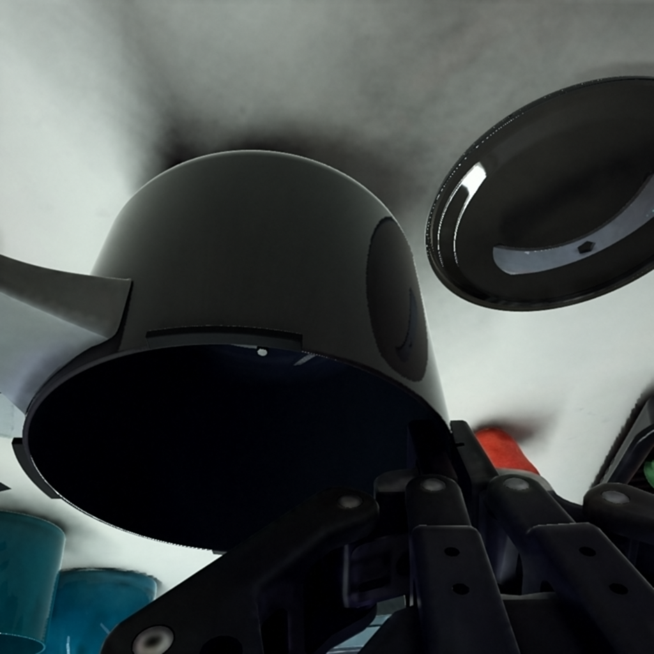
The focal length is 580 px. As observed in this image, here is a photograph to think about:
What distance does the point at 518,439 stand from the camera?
0.386 meters

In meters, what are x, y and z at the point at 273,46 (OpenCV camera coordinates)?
(-0.015, -0.081, 0.168)

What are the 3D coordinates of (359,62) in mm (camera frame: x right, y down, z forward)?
(10, -79, 173)

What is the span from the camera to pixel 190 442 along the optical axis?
0.216 metres

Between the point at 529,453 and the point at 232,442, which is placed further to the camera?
the point at 529,453

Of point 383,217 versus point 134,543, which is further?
point 134,543

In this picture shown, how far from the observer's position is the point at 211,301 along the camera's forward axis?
123mm

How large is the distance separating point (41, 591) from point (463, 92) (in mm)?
430

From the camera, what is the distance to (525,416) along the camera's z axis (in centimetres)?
36.1

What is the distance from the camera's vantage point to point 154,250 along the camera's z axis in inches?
5.51

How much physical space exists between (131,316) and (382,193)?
0.388 feet

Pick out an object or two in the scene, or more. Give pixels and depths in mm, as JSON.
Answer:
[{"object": "black pot lid", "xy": [533, 210], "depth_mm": 210}]

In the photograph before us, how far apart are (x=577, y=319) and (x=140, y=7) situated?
0.230 meters

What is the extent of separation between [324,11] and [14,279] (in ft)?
0.359

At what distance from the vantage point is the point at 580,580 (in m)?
0.087

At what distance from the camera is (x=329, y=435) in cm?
22.1

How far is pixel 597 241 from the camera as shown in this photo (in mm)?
211

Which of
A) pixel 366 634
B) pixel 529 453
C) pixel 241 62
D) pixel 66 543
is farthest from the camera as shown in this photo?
pixel 366 634
